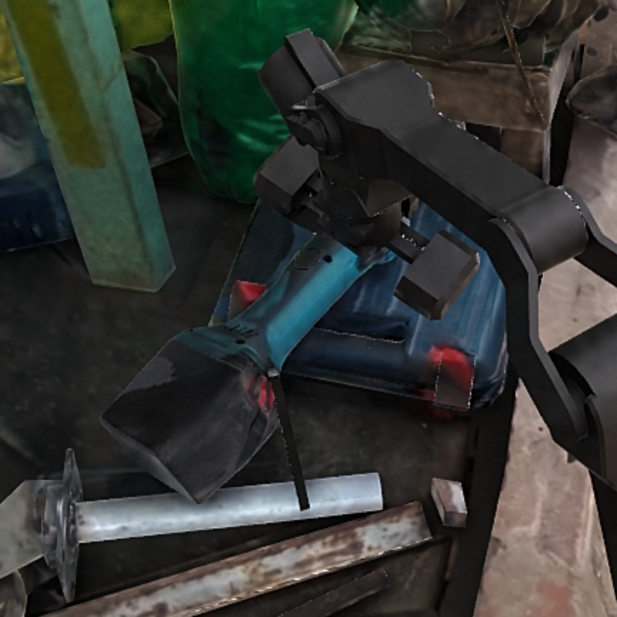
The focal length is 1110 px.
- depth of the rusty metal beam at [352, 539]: 102.1 centimeters
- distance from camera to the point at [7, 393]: 116.5 centimeters
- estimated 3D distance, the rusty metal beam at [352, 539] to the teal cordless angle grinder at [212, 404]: 18.2 centimeters
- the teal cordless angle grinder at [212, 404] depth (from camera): 96.2 centimeters
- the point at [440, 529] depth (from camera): 102.2 centimeters
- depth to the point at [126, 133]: 107.5 centimeters
